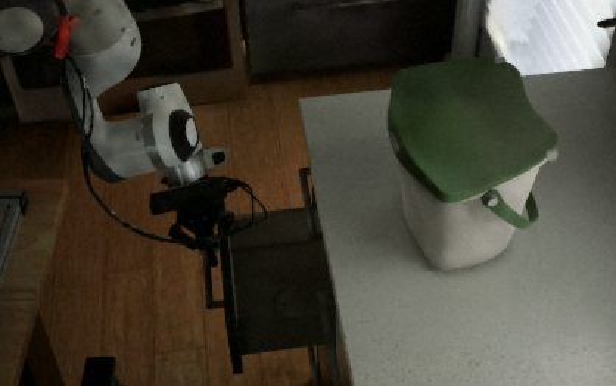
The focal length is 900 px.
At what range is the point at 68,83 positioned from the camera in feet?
4.512

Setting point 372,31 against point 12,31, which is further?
point 372,31

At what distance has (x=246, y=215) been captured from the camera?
1811 mm

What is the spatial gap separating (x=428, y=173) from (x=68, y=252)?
1.662 meters

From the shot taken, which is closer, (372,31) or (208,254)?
(208,254)

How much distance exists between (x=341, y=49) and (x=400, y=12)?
0.231 meters

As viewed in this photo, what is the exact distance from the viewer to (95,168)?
1.509 meters

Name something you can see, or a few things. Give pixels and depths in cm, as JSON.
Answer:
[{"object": "drawer", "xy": [369, 11], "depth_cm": 293.0}, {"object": "white bin", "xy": [494, 143], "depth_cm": 127.6}]

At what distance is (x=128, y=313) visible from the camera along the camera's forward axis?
8.207 feet

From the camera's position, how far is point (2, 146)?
2989mm

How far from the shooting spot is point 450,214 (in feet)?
4.204

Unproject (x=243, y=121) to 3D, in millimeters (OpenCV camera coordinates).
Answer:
(-215, -240, 3044)

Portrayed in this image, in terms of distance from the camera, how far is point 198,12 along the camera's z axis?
2.755 meters

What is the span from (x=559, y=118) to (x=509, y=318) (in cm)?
47.6

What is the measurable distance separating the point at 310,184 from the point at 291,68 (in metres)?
0.454

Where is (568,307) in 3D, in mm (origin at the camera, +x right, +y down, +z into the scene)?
(391, 172, 1353)

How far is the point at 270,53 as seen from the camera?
2.987 metres

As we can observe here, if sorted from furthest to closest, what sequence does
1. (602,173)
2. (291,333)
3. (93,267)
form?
(93,267), (291,333), (602,173)
